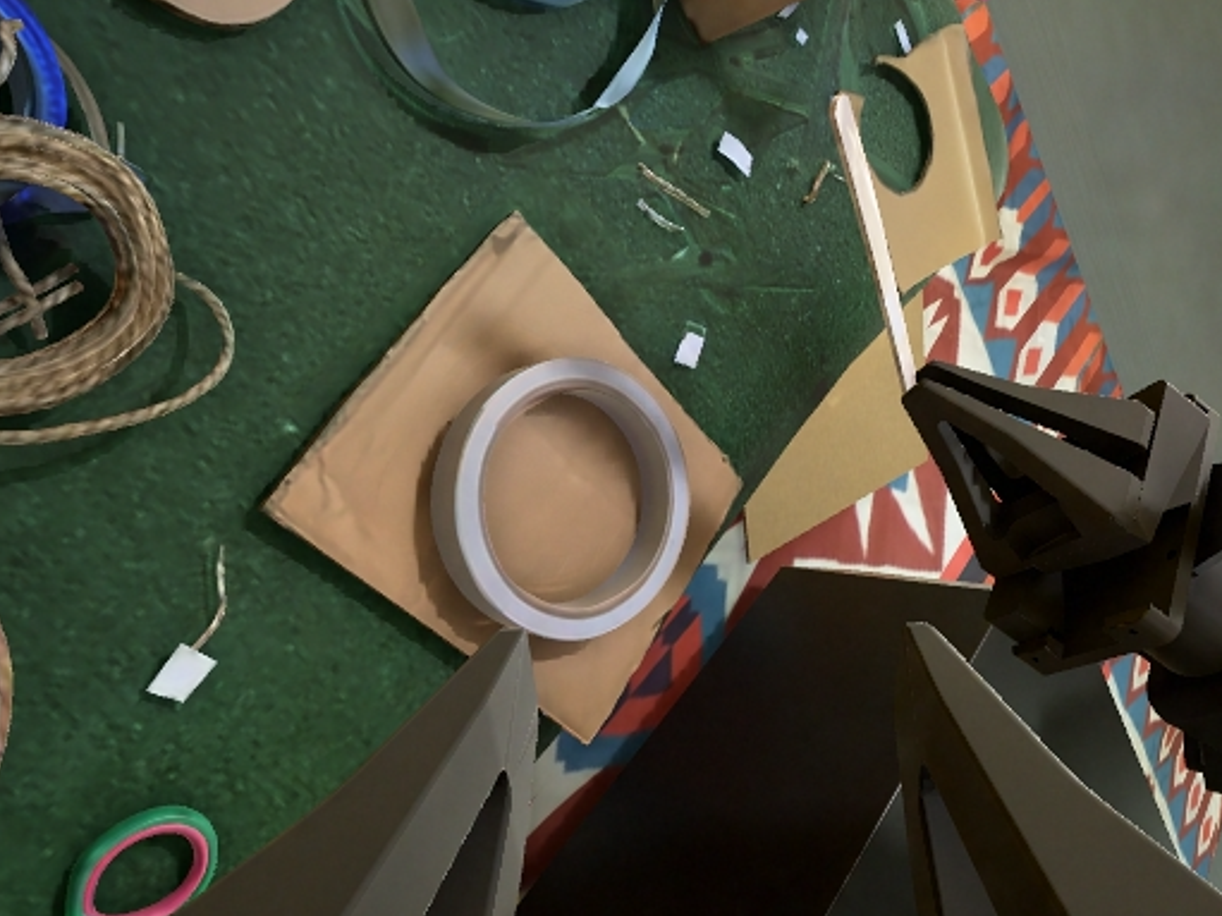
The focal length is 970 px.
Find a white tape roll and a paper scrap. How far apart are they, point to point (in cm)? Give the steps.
White tape roll: at (457, 503), depth ≈ 30.3 cm
Paper scrap: at (182, 673), depth ≈ 26.6 cm
Difference in the image plane ≈ 7.8 cm
Depth difference = 30.3 − 26.6 = 3.7 cm
Total distance = √(difference in the image plane² + depth difference²) = √(7.8² + 3.7²) = 8.6 cm
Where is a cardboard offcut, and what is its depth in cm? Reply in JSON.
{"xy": [931, 237], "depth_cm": 51.6}
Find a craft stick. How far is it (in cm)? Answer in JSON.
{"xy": [902, 350], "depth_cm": 32.8}
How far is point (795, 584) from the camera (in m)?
0.761
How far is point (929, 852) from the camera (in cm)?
9.6
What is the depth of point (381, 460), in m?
0.303
